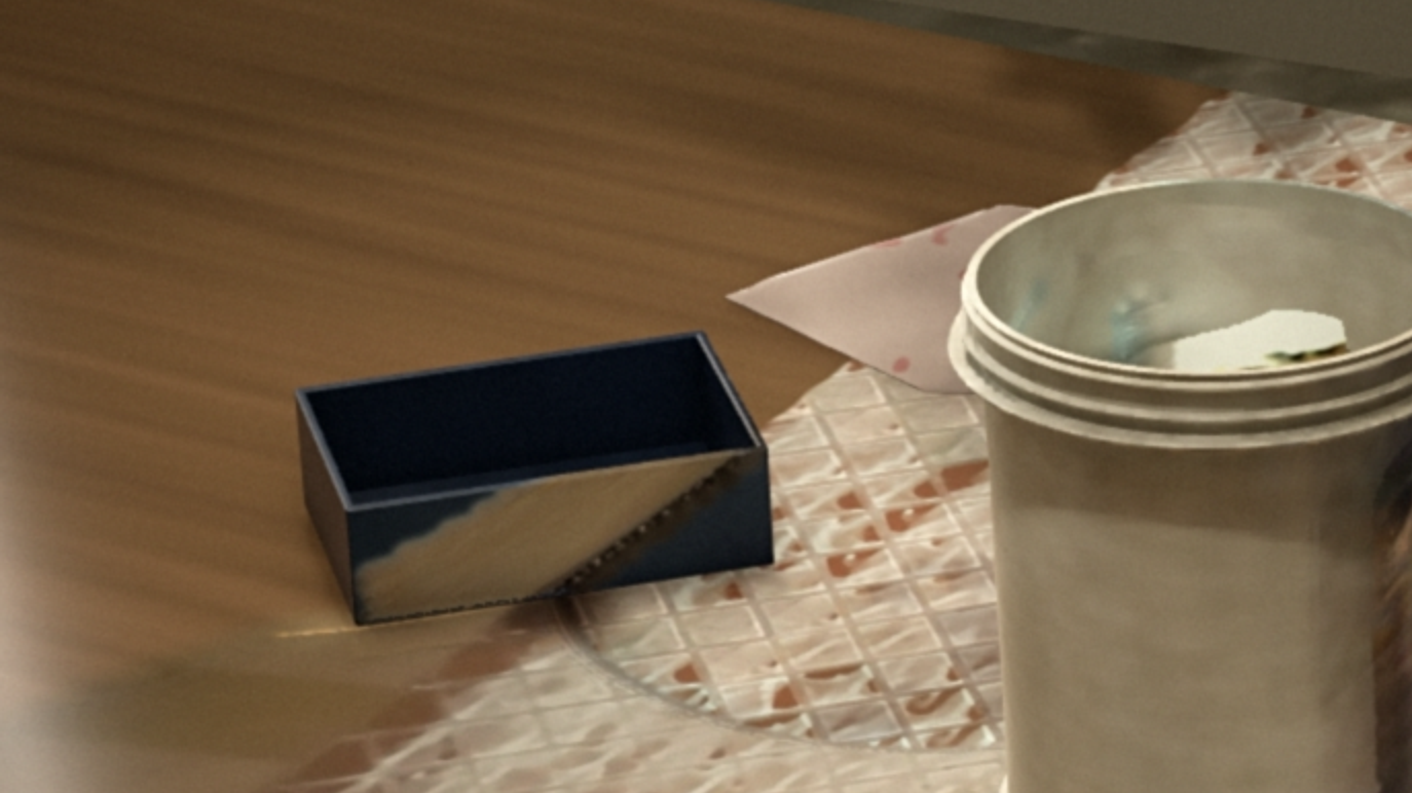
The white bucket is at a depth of 2.07 m.
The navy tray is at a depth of 2.44 m.
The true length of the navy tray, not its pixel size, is 0.14 m.
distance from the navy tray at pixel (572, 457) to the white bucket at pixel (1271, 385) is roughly 0.42 m
